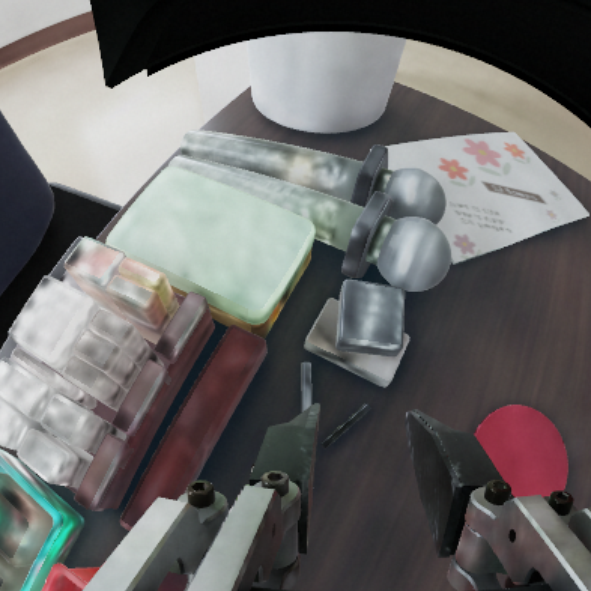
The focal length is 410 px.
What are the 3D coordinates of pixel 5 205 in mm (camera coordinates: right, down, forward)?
(-428, -160, 498)

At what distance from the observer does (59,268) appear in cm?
25.6

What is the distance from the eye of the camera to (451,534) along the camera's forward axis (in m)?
0.073

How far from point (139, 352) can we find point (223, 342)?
0.056 metres

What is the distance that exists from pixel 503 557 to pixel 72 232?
0.738 m

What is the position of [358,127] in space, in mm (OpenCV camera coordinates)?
(61, -177, 396)

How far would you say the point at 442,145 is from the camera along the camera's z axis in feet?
1.303

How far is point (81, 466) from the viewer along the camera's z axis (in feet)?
0.656

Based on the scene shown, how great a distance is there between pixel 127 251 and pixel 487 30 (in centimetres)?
28.7

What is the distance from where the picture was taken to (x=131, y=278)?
0.229 meters

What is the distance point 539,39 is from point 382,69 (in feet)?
1.276

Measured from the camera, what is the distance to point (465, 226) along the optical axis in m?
0.340

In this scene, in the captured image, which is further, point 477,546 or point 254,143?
point 254,143

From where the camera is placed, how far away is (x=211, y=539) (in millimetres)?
60

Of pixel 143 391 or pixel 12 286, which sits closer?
pixel 143 391

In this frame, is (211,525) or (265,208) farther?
(265,208)

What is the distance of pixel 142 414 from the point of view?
0.220 meters
